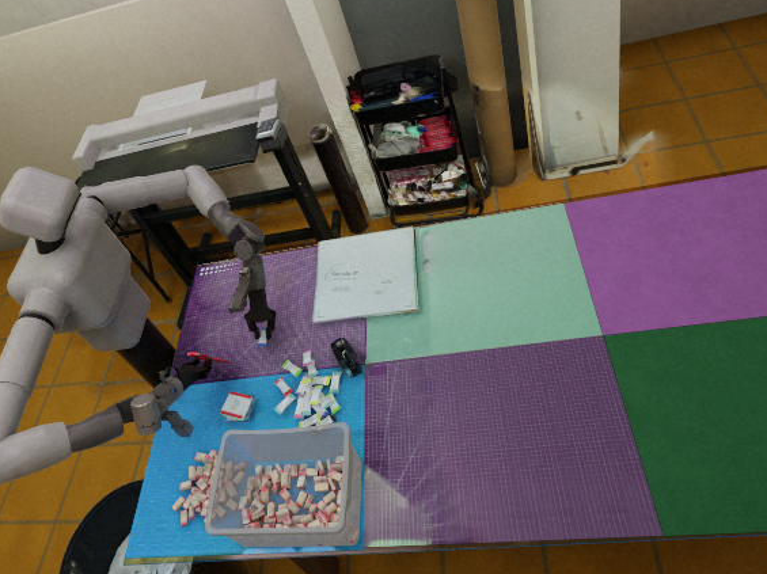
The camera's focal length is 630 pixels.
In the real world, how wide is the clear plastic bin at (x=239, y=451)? 1.1 feet or so.
